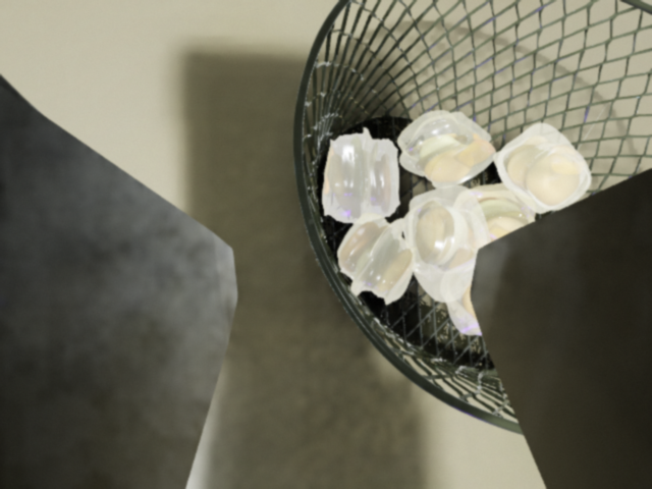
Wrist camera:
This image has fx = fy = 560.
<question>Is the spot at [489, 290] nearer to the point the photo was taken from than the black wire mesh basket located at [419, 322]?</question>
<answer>yes</answer>
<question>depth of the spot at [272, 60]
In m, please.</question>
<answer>roughly 0.287m</answer>
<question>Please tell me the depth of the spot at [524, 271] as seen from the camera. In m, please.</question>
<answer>roughly 0.081m</answer>
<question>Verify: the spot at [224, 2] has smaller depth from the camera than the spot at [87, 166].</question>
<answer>no</answer>
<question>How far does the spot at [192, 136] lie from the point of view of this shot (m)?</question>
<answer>roughly 0.267m</answer>
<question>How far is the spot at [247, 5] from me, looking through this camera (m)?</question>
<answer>roughly 0.289m</answer>
